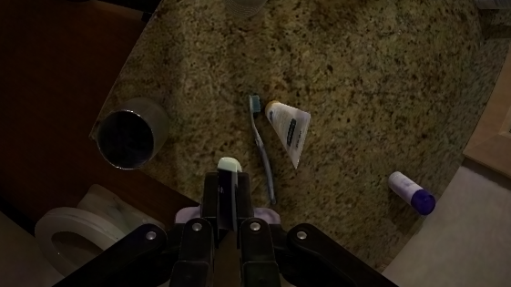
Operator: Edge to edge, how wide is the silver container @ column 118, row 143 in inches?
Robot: ~3.0 inches
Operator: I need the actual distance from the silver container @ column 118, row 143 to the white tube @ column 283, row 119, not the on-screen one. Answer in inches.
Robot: ~9.4 inches
